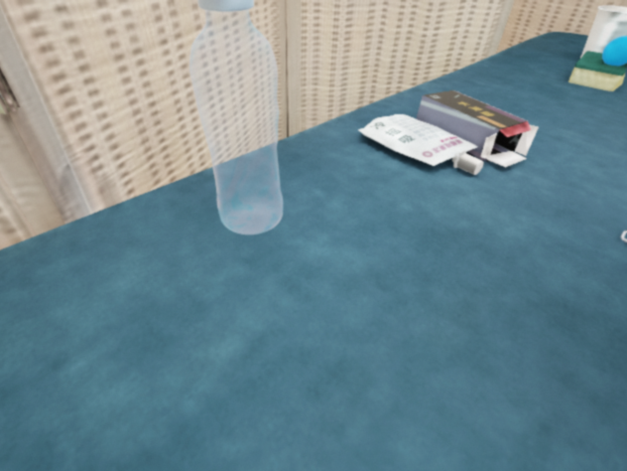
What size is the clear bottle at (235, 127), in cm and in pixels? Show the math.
Real span ≈ 15.1 cm
Edge pixels: (231, 12), (240, 233)
Apparent span = √((240 − 231)² + (233 − 12)²) = 221 px
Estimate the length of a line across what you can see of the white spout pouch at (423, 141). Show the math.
Real span ≈ 11.6 cm
Edge pixels: (371, 121), (461, 156)
Apparent span = √((461 − 371)² + (156 − 121)²) = 97 px
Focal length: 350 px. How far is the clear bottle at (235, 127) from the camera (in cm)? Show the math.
Distance = focal length × real span ÷ apparent span = 350 × 15.1 ÷ 221 = 23.9 cm
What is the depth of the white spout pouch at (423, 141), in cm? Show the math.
Distance = focal length × real span ÷ apparent span = 350 × 11.6 ÷ 97 = 41.9 cm
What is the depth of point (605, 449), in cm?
17.9
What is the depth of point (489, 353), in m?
0.218
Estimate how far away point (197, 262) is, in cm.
27.2
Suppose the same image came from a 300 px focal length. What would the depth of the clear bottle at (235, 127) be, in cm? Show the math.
Distance = focal length × real span ÷ apparent span = 300 × 15.1 ÷ 221 = 20.5 cm
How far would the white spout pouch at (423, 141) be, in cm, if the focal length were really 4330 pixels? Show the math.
Distance = focal length × real span ÷ apparent span = 4330 × 11.6 ÷ 97 = 517.8 cm
